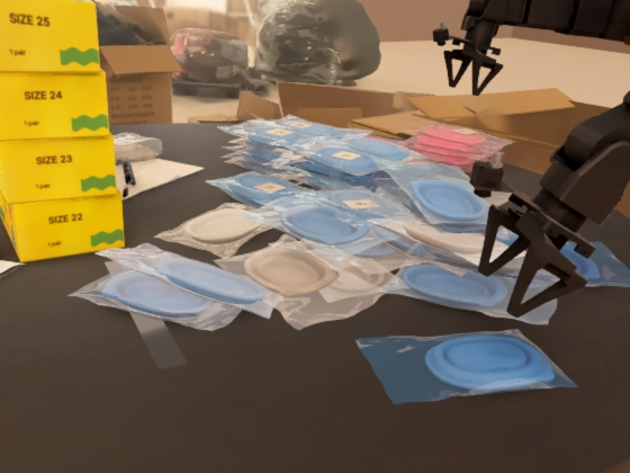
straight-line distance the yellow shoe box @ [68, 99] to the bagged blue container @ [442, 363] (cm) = 56.7
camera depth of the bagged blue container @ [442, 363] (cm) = 71.7
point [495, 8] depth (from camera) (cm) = 142.4
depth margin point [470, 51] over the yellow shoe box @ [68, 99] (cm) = 56.4
